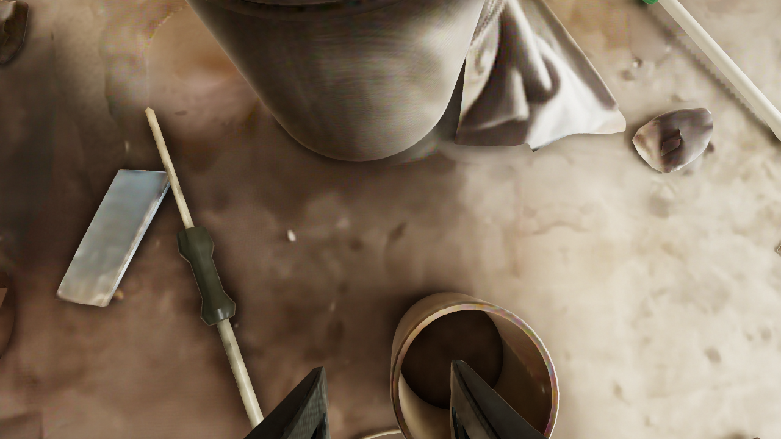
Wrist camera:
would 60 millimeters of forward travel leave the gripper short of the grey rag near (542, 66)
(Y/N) Y
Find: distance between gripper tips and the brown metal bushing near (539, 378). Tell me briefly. Around 62 millimeters to the brown metal bushing near (539, 378).
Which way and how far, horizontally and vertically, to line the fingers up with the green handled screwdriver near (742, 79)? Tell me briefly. Just 203 millimeters right and 107 millimeters up.
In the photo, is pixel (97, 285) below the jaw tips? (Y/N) N.
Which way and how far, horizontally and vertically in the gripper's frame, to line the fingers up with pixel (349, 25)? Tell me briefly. The gripper should go 9 millimeters left and 100 millimeters up.
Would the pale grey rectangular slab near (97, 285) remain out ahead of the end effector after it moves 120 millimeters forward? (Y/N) N
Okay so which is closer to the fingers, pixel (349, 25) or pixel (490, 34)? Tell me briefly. Pixel (349, 25) is nearest.
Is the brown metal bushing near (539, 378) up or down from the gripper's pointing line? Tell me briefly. You'd move down.
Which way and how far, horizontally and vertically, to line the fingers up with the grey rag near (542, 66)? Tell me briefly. It needs 79 millimeters right and 109 millimeters up.
